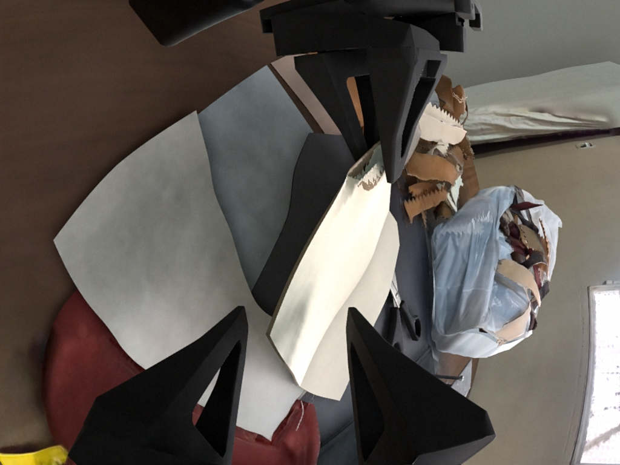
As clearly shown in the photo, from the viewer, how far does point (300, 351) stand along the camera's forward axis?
0.128m

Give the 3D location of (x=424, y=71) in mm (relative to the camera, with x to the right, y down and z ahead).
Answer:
(59, -83, 117)

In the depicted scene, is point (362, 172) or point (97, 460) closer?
point (97, 460)

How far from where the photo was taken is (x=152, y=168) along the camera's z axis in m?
0.131

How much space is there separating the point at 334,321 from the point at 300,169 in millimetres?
120

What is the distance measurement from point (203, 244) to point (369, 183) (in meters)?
0.098

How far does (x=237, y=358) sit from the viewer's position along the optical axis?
10.0cm

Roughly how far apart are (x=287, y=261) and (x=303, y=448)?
0.144 m

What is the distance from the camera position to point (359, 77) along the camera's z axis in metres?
0.148

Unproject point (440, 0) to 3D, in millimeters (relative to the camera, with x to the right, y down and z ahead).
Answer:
(51, -91, 73)

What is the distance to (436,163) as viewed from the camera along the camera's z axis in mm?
309

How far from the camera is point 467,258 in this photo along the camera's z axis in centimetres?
30.7

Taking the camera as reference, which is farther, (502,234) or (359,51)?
(502,234)

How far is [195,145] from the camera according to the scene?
14.8cm

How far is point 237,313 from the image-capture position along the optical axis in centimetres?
10.3

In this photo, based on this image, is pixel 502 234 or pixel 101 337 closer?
pixel 101 337

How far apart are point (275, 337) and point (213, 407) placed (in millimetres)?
43
